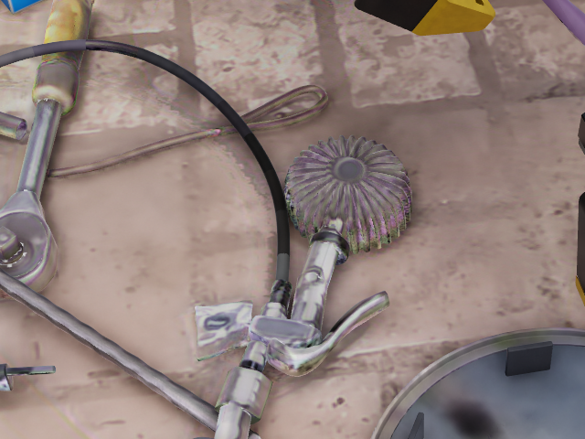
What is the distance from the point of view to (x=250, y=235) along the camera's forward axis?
0.798 metres

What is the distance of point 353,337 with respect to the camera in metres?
0.740

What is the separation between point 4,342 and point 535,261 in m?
0.312

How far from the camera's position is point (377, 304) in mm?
726

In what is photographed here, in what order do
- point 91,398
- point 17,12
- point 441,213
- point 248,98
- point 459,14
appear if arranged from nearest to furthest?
1. point 459,14
2. point 91,398
3. point 441,213
4. point 248,98
5. point 17,12

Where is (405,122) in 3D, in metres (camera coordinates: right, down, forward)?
(0.074, -0.064, 0.858)

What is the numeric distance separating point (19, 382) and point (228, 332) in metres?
0.119

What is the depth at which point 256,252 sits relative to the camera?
788mm

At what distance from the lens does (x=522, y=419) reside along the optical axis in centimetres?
68.8

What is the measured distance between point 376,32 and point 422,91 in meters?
0.069

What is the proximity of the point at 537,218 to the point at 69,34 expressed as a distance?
1.119ft

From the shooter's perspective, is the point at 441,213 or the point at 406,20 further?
the point at 441,213

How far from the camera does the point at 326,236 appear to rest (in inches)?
29.65

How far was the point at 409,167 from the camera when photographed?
82.9 cm

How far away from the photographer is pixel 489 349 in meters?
0.709

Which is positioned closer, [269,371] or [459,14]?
[459,14]

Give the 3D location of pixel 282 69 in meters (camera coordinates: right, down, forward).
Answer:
(-0.007, -0.102, 0.900)
